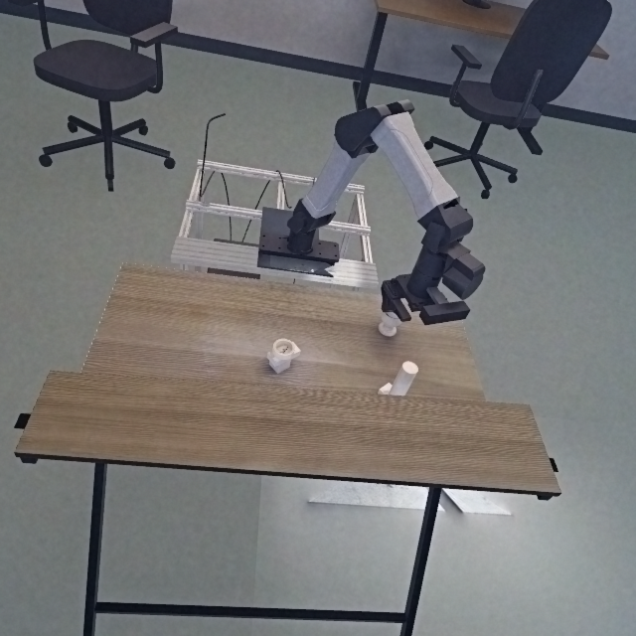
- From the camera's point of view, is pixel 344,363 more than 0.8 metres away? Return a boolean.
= true
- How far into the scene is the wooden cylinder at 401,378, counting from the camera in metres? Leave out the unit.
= 0.947
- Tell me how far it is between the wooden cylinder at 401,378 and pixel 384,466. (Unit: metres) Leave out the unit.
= 0.210
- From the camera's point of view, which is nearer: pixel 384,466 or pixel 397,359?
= pixel 384,466
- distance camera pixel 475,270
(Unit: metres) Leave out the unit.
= 0.896
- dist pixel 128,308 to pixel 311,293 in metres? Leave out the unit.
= 0.403
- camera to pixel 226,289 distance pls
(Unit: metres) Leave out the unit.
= 1.164
